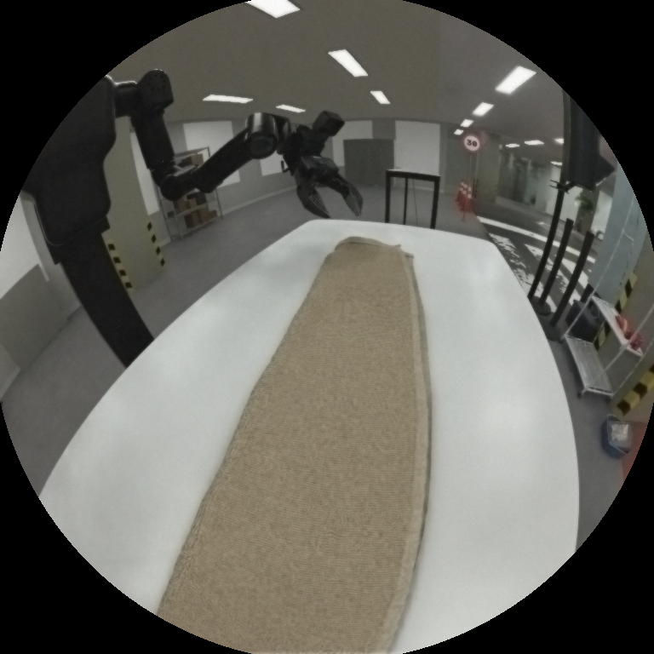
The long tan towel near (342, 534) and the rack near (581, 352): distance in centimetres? About 206.2 centimetres
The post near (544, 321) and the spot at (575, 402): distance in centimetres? About 77.1 centimetres
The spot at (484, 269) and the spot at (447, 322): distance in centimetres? About 23.5 centimetres
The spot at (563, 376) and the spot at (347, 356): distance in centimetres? About 175.5 centimetres
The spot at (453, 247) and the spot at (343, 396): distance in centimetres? About 49.3 centimetres
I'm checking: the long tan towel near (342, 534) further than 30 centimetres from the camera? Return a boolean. False
